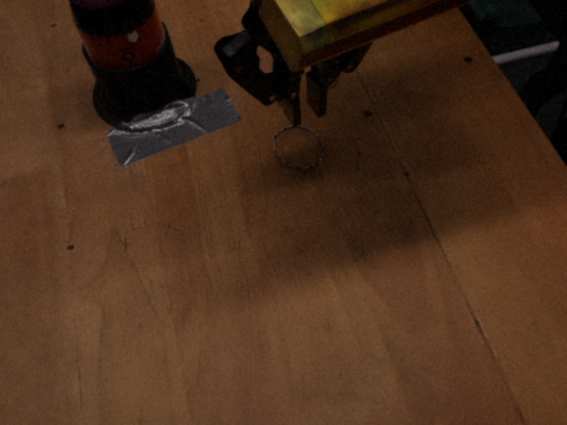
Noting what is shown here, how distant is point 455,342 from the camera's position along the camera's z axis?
0.387m

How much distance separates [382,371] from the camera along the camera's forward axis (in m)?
0.378

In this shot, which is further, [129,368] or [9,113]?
[9,113]

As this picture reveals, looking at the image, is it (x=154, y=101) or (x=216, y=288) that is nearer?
(x=216, y=288)

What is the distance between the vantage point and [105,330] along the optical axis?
0.400 meters

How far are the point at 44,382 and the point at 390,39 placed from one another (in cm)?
46.4

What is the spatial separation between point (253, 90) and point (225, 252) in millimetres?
140

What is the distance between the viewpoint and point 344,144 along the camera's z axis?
19.03 inches

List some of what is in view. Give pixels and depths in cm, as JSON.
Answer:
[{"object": "black taped holder", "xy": [140, 113], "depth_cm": 50.3}, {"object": "dark jar", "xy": [127, 44], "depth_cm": 43.1}]

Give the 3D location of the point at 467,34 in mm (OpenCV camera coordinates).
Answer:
(200, -193, 552)

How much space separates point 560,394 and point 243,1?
1.646 ft

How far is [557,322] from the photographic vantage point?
1.287ft

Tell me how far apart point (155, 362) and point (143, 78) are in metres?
0.248

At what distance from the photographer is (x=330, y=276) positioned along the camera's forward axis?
41.7 centimetres

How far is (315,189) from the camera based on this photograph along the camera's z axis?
18.07 inches

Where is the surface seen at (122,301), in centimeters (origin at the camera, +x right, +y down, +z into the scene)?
(-13.0, 7.2, 41.1)

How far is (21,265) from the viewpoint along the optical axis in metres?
0.430

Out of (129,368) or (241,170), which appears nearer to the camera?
(129,368)
